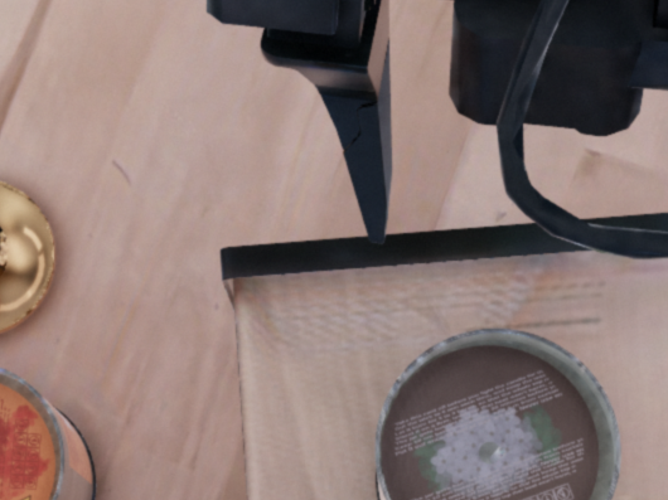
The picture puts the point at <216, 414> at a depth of 100 centimetres.
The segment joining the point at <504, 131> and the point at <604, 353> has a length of 38 centimetres.
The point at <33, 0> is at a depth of 104 centimetres.
